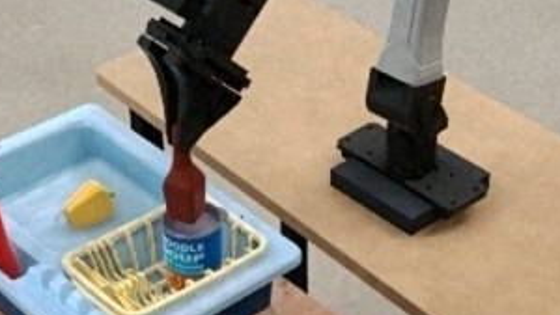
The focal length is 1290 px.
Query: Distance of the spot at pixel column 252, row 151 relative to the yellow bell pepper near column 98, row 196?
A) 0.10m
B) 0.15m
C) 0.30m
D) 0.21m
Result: C
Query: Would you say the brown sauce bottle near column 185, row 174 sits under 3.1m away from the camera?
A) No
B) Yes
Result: B
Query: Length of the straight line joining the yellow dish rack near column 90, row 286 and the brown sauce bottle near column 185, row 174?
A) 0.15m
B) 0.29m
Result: A
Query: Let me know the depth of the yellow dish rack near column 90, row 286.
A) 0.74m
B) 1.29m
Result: B
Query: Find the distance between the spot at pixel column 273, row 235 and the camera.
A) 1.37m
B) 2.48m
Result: A
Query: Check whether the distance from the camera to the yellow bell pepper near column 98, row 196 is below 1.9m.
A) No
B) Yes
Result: B
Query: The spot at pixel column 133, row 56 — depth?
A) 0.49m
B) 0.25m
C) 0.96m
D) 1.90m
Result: D
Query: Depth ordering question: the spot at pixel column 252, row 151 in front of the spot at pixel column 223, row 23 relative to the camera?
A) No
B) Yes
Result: A
